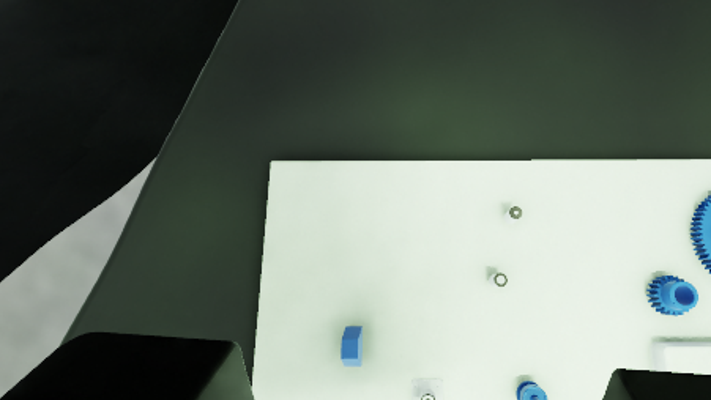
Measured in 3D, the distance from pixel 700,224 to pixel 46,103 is 36.7 inches.
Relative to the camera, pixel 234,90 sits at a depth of 12.7 inches.
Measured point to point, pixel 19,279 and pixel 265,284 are 43.5 inches apart.
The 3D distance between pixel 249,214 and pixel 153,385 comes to 10.3 inches.
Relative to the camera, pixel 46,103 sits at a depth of 32.3 inches.
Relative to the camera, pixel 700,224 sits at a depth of 9.8 inches.
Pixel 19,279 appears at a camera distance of 44.8 inches.
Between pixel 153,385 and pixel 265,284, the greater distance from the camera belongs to pixel 265,284.
